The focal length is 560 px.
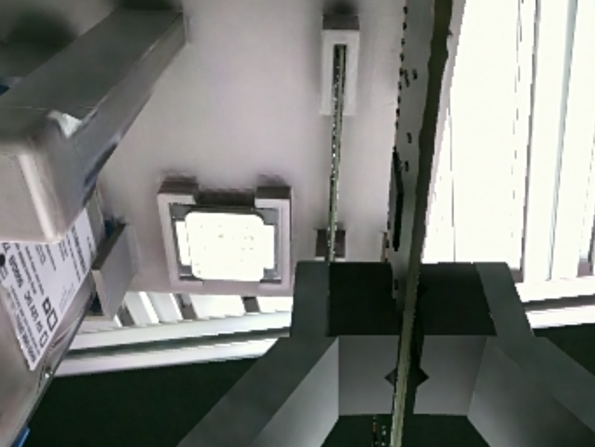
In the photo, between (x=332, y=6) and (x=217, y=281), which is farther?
(x=217, y=281)

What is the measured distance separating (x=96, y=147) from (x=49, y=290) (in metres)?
0.10

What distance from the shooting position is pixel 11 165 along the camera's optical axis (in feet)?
0.42

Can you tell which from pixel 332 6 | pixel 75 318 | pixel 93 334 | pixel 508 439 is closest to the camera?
pixel 508 439

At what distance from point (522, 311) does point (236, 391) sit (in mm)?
39

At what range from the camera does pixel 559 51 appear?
25.0 cm

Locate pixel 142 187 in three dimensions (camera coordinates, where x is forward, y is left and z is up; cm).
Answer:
(29.5, 7.9, 1.8)

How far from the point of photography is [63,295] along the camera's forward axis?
0.822ft

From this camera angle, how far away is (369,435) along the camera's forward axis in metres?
1.74

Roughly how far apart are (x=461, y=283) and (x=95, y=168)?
0.12m

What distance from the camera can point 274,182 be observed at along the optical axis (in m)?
0.29

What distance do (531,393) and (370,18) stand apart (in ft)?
0.67

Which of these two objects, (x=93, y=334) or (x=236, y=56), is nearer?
(x=236, y=56)

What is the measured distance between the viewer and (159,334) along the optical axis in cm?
36.3

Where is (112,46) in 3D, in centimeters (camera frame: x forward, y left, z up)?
(20.5, 6.4, 6.2)

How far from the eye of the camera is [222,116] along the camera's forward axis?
0.888ft

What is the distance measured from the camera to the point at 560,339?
1472mm
